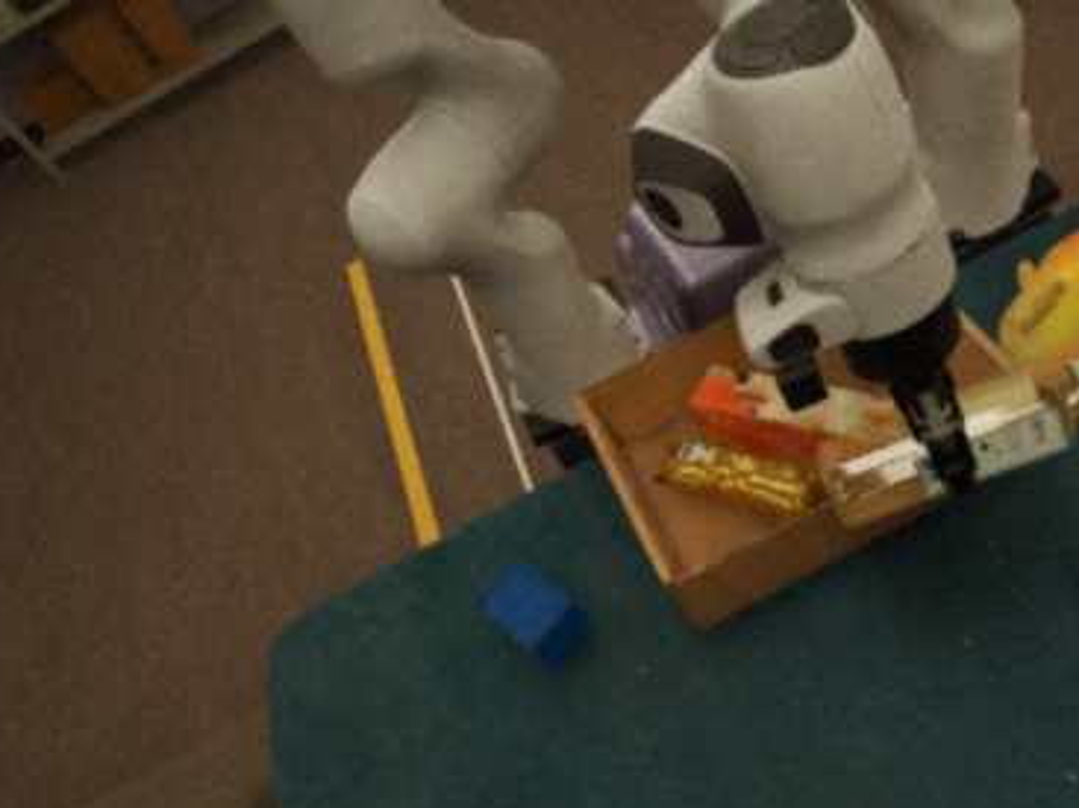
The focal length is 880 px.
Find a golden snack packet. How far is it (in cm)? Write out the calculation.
Pixel: (727, 477)
Edges: (735, 510), (749, 452)
Size in pixels = √((749 − 735)² + (510 − 452)²) = 60 px
Physical size ≈ 6.0 cm
Depth = focal length × physical size ÷ size in pixels = 880 × 6.0 ÷ 60 = 88.0 cm
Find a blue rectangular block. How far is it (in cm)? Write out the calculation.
Pixel: (513, 600)
Edges: (491, 576), (576, 648)
Size in pixels = √((576 − 491)² + (648 − 576)²) = 111 px
Physical size ≈ 11.3 cm
Depth = focal length × physical size ÷ size in pixels = 880 × 11.3 ÷ 111 = 89.6 cm
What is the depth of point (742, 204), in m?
0.49
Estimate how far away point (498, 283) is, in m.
0.87
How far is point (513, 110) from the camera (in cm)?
78.5
